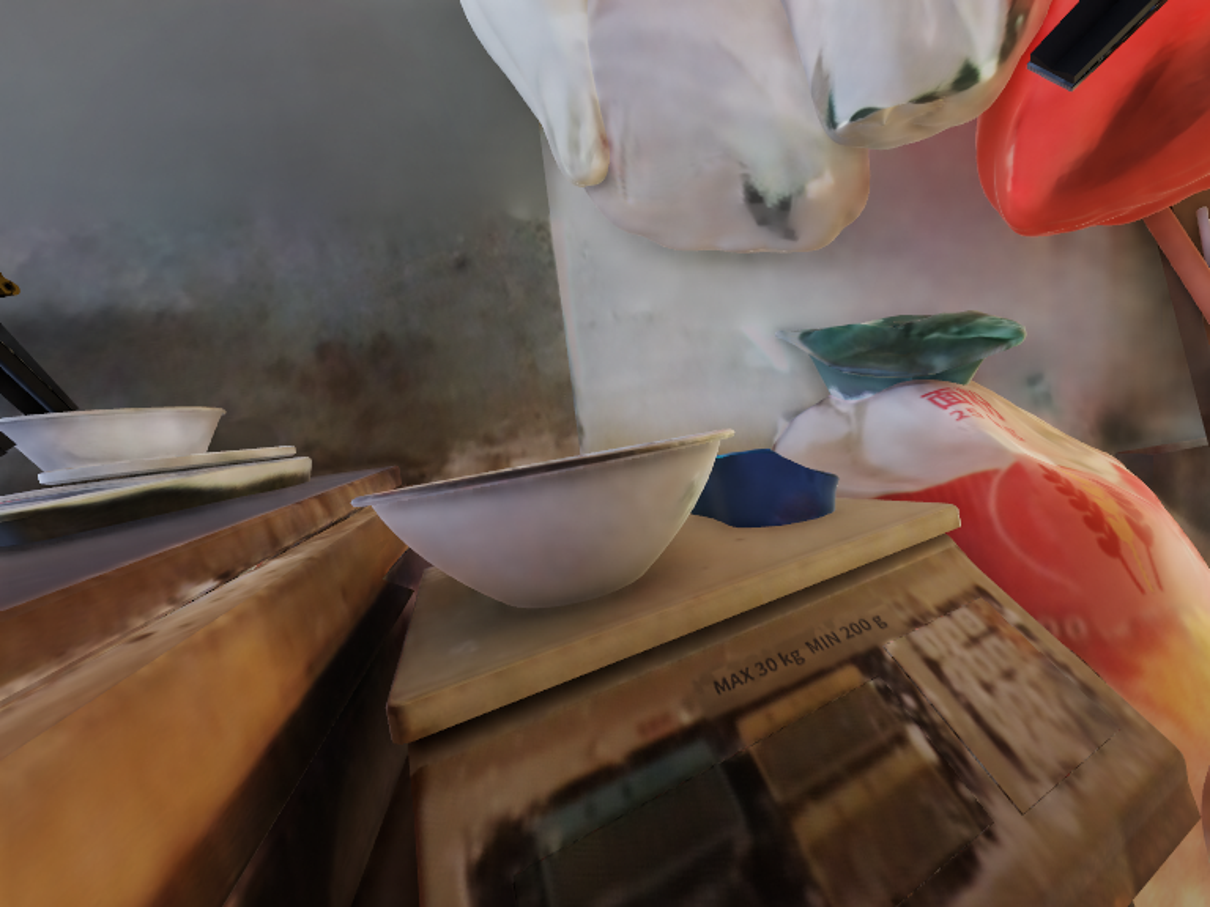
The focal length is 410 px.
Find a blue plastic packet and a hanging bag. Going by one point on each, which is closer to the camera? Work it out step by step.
Blue plastic packet: at (755, 495), depth ≈ 27.3 cm
Hanging bag: at (560, 59), depth ≈ 32.8 cm
Comparison: 27.3 < 32.8
Closer: blue plastic packet
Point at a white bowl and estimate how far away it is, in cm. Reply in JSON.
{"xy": [457, 523], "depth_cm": 15.5}
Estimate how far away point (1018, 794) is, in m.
0.157
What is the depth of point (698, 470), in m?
0.185
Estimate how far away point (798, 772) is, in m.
0.153
